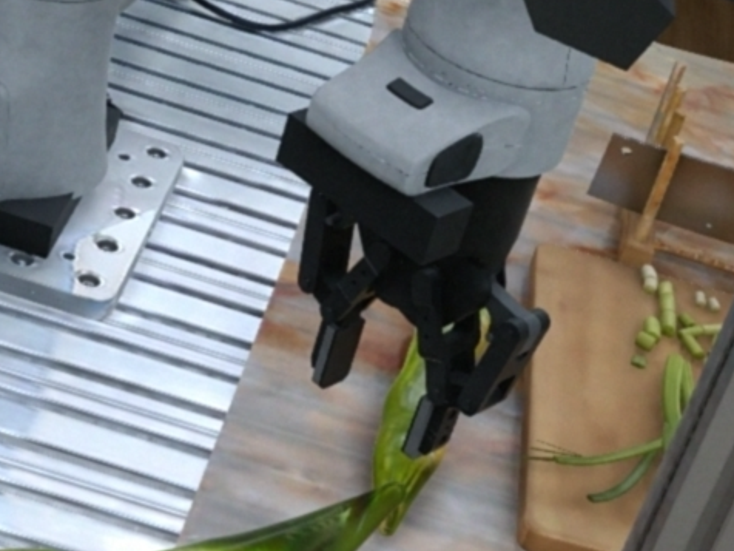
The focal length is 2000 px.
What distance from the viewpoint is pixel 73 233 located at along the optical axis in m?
1.31

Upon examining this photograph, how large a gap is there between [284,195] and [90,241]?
0.20m

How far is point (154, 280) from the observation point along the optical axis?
132.4 cm

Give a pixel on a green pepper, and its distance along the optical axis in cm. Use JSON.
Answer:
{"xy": [330, 536], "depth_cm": 102.8}

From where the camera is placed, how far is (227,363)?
1.26m

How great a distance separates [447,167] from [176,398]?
0.42m

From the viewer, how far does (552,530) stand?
118.0 centimetres

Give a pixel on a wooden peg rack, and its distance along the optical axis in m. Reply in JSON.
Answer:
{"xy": [642, 227], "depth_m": 1.490}

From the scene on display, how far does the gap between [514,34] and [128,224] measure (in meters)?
0.55

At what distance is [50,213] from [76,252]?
0.04m

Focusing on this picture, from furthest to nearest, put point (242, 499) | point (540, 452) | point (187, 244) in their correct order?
point (187, 244)
point (540, 452)
point (242, 499)

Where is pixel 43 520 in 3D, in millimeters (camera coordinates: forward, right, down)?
(1098, -178, 135)

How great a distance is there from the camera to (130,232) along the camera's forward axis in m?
1.33

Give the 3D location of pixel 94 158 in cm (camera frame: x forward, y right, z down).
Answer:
(131.5, -17.9, -7.7)

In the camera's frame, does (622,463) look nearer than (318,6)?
Yes

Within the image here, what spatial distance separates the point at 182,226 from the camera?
1399 millimetres

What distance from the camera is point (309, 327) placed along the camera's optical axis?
1.32 m

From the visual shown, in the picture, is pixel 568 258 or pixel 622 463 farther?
pixel 568 258

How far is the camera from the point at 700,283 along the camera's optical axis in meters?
1.51
